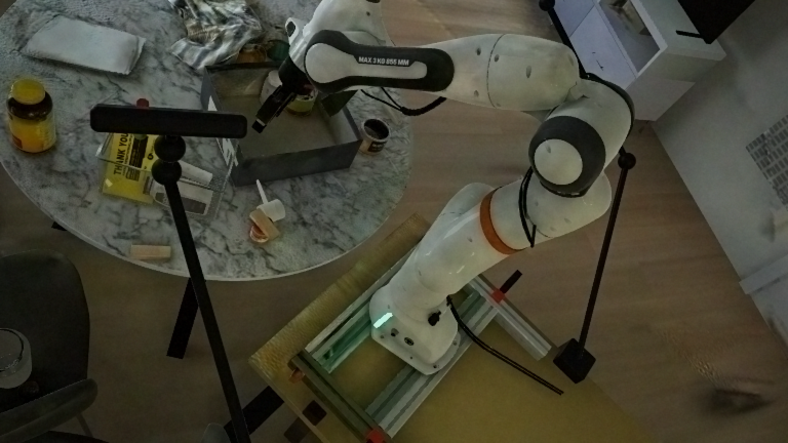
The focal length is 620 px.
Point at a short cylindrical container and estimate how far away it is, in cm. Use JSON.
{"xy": [378, 127], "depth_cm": 167.8}
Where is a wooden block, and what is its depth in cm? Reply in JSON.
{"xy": [261, 219], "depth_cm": 134.1}
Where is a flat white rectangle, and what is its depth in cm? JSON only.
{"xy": [46, 42], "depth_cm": 144.8}
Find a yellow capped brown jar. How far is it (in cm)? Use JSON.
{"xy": [36, 118], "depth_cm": 122.0}
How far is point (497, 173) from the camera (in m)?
2.905
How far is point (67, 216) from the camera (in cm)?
126.0
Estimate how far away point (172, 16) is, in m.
1.657
